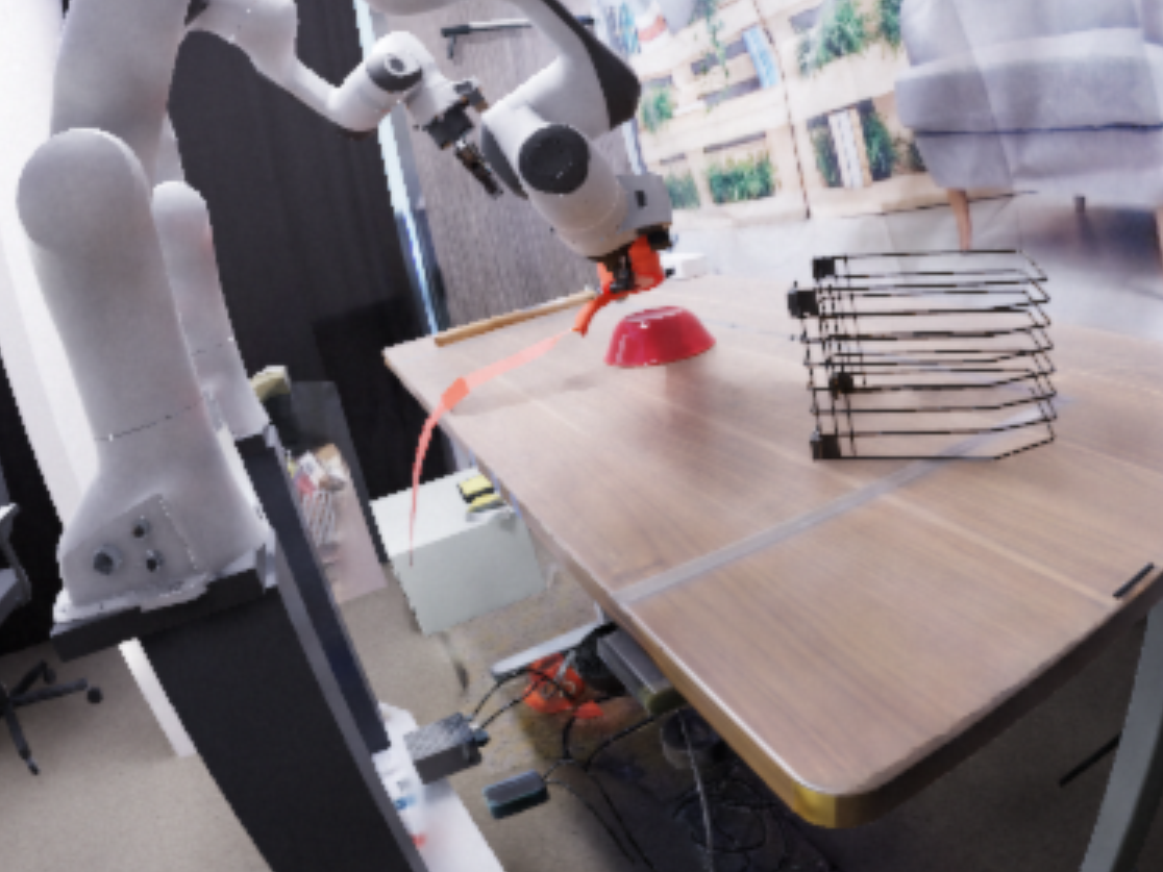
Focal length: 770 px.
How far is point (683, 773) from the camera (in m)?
1.460
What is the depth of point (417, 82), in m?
1.155
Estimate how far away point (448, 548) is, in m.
2.127
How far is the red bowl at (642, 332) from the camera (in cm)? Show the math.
Actual size ≈ 13.8 cm
Edges: (609, 346), (706, 326)
Size in pixels = √((706 - 609)² + (346 - 326)²) = 99 px
Depth = focal length · actual size / size in pixels = 770 · 13.8 / 99 = 107.3 cm
